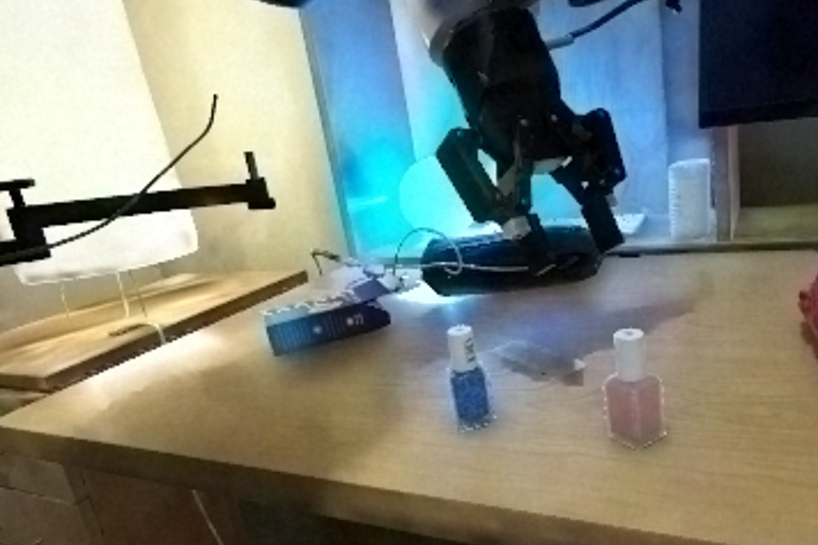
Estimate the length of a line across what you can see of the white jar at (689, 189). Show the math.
True span ≈ 10.2 cm
Edge pixels: (689, 160), (689, 238)
Span in pixels = 238 - 160 = 78 px
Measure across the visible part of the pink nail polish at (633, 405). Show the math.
True span ≈ 4.1 cm
Edge pixels: (632, 381), (637, 448)
Span in pixels = sqrt((637 - 632)^2 + (448 - 381)^2) = 67 px
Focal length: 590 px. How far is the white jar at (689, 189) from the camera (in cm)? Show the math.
Distance = focal length * true span / span in pixels = 590 * 10.2 / 78 = 77.2 cm
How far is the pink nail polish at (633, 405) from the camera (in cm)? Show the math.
Distance = focal length * true span / span in pixels = 590 * 4.1 / 67 = 36.1 cm
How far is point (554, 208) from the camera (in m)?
1.078
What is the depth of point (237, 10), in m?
1.263
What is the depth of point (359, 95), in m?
1.019
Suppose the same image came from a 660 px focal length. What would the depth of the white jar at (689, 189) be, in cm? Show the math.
Distance = focal length * true span / span in pixels = 660 * 10.2 / 78 = 86.3 cm
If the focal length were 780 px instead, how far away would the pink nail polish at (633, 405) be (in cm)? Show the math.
Distance = focal length * true span / span in pixels = 780 * 4.1 / 67 = 47.7 cm
